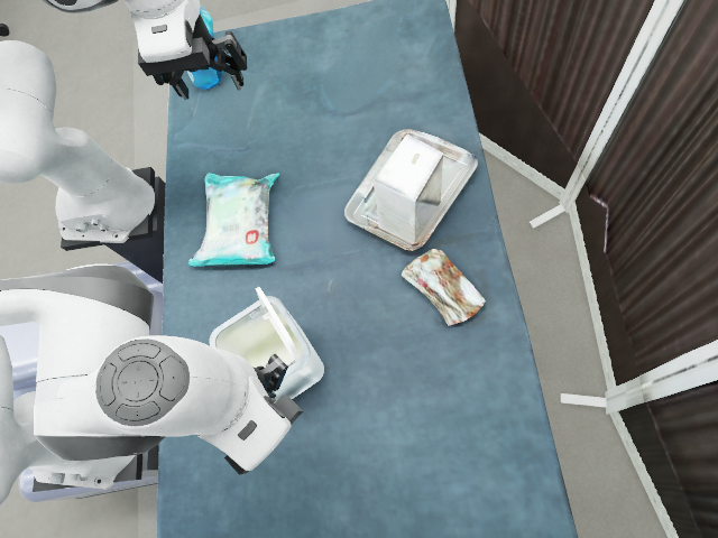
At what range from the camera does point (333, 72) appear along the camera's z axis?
49.03 inches

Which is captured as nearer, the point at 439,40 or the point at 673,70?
the point at 673,70

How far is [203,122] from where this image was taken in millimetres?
1244

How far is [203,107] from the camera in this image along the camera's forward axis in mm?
1262

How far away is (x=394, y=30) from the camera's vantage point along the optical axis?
1265 mm

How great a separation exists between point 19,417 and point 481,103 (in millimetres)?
1534

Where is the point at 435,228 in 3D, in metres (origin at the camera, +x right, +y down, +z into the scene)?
(0.157, -0.084, 1.066)

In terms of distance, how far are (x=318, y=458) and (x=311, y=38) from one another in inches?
38.62

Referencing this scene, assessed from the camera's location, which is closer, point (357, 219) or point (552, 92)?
point (357, 219)

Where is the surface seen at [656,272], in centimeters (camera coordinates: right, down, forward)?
(68.0, 0.9, 119.1)

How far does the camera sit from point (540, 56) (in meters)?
1.384

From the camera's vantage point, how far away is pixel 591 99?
4.473ft

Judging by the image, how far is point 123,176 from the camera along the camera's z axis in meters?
1.079

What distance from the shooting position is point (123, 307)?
0.491m

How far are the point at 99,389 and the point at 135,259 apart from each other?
3.099 ft

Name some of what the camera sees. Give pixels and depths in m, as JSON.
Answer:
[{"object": "snack bag", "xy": [451, 300], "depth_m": 0.978}, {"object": "white cardboard box", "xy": [403, 177], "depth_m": 0.901}]

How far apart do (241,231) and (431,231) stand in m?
0.390
